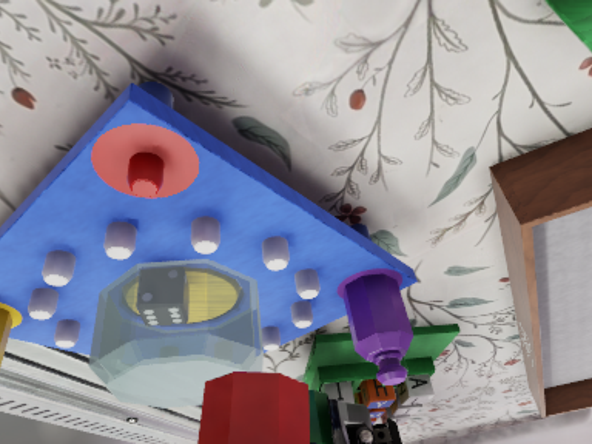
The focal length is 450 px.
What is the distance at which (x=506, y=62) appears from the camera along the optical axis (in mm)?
146

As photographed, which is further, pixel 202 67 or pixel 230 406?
pixel 202 67

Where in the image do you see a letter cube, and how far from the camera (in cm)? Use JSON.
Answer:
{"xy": [417, 392], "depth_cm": 33.0}

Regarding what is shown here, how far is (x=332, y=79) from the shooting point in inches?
5.60

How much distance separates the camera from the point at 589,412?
570mm

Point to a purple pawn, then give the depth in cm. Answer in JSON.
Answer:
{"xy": [383, 312], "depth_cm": 17.3}

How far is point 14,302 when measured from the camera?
0.546ft

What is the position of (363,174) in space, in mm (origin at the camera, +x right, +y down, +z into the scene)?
(27, -19, 180)

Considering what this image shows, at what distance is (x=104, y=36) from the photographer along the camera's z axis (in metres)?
0.121

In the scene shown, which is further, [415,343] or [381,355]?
[415,343]

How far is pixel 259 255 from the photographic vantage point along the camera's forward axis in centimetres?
16.2

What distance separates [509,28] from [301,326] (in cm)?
13.3

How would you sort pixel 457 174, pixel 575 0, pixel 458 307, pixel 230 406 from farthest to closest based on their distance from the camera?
pixel 458 307
pixel 457 174
pixel 575 0
pixel 230 406

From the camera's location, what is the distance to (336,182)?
0.182 m

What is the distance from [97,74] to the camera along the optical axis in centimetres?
12.9

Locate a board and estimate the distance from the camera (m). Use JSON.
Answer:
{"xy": [144, 279], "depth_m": 0.152}

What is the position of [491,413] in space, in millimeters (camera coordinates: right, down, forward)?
(241, 237, 564)

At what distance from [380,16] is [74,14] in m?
0.082

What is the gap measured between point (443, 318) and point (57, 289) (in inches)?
9.42

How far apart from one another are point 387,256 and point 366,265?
0.011 m
